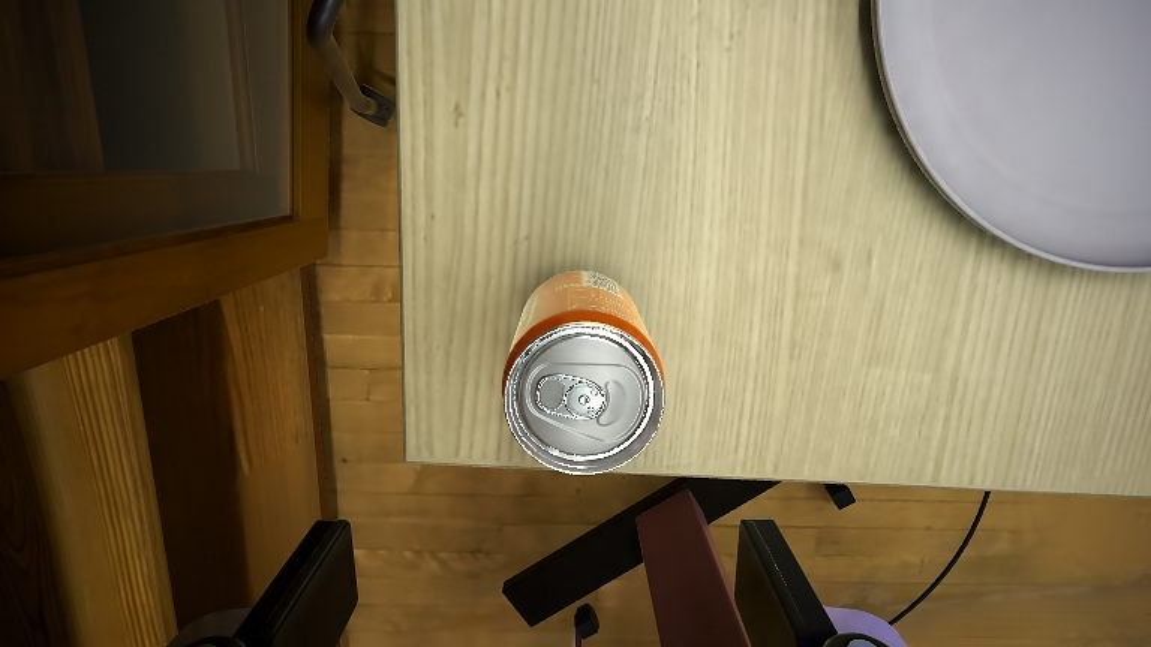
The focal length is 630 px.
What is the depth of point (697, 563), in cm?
83.8
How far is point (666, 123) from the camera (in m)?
0.29
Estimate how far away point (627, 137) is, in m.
0.29
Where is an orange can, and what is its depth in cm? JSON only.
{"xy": [586, 424], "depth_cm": 21.4}
